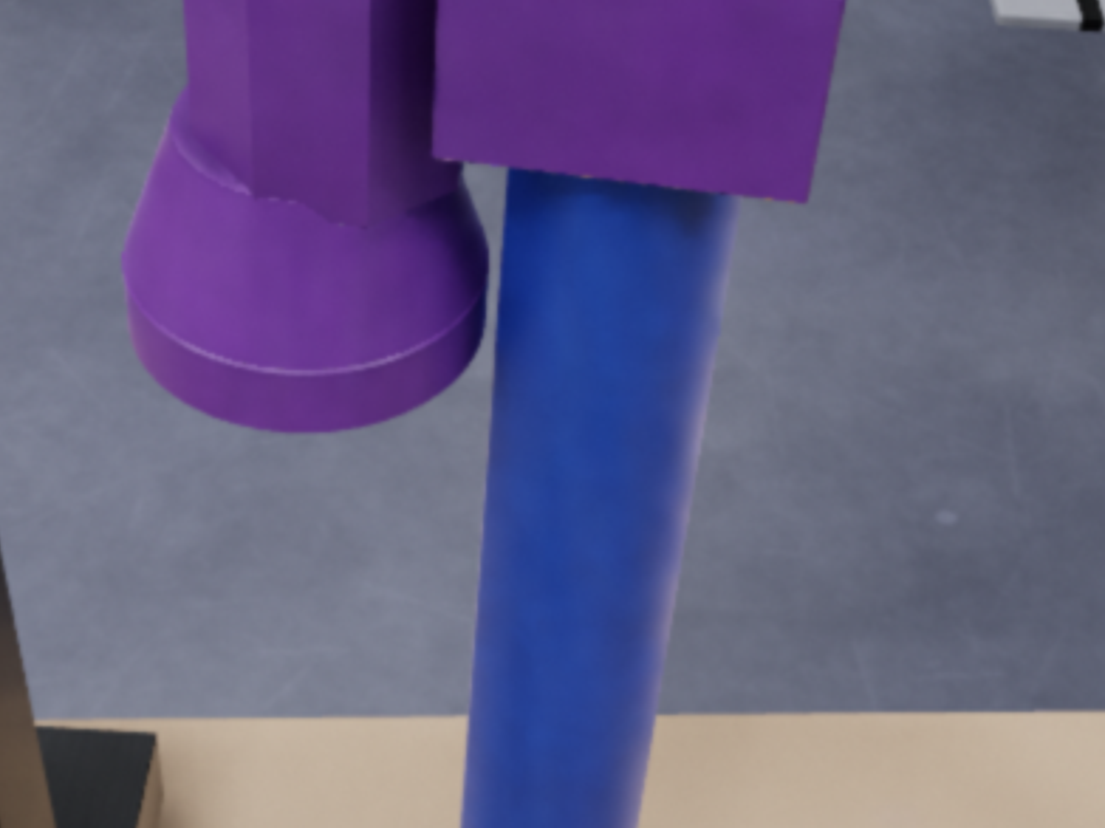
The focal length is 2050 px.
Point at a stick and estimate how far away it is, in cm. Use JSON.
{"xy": [600, 439], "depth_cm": 14.8}
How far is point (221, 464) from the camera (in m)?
1.583
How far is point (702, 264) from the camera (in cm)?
14.1
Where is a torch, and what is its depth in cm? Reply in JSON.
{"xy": [306, 250], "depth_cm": 13.5}
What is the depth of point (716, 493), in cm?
163.2
